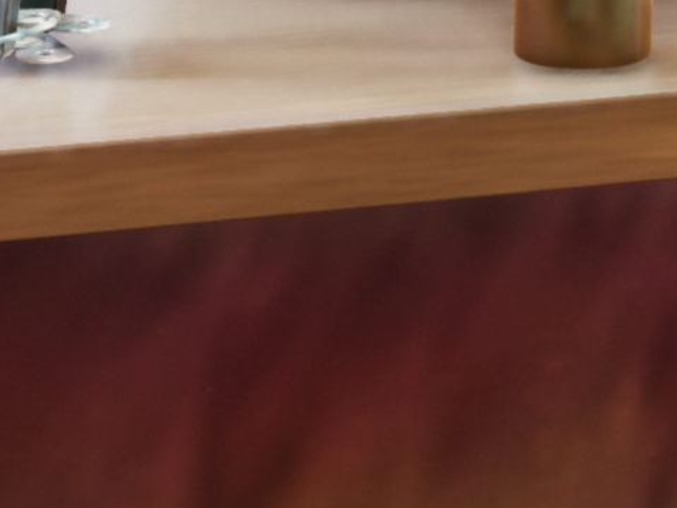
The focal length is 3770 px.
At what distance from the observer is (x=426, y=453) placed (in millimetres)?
830

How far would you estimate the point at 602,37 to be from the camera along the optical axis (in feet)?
2.761

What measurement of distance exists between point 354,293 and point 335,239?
0.043ft

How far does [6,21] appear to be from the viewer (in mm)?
835

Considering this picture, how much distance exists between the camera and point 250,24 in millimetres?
894

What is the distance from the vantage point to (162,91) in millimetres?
830

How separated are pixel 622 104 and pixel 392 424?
8.6cm

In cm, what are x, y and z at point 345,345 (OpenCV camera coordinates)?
(0.2, 2.0, 81.7)

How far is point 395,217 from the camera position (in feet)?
2.666

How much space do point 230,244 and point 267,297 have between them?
0.015 metres

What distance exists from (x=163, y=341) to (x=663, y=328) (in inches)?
4.54

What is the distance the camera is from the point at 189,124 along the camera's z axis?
80.2 centimetres

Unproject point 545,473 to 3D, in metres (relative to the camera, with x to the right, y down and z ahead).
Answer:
(0.046, 0.049, 0.840)

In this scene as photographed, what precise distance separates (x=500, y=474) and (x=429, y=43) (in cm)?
10.6

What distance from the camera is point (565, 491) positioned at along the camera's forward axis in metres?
0.843

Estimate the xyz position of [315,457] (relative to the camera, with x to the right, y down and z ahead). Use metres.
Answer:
(-0.005, 0.044, 0.822)

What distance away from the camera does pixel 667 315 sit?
83.9cm

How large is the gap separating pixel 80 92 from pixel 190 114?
0.032 meters
